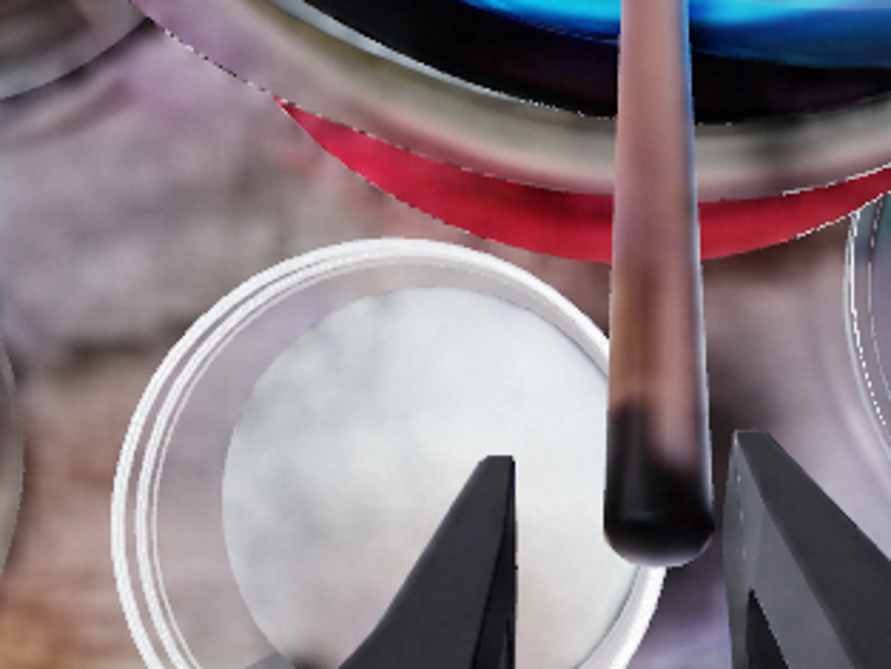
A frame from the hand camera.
Input: How far do I need to slide sideways to line up with the brown wooden utensil at <667, 337> in cm? Format: JSON Count right as positive.
Output: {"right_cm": 0.5}
Input: Find the distance between the brown wooden utensil at <667, 337> and the camera. In cm, please. Format: JSON
Output: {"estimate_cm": 12.2}
Input: how far left-right is the spot at <240, 49> relative to the hand
In cm, please. Format: JSON Use signs: + is right.
Output: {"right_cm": -5.9}
Input: Can you tell which is nearer the fingertips, the spot at <869, 15> or the spot at <619, 175>? Format: JSON
Output: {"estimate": "spot at <619, 175>"}
Input: What's the distance to the spot at <240, 49> from the camera position in cm? Format: JSON
Output: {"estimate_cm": 19.6}
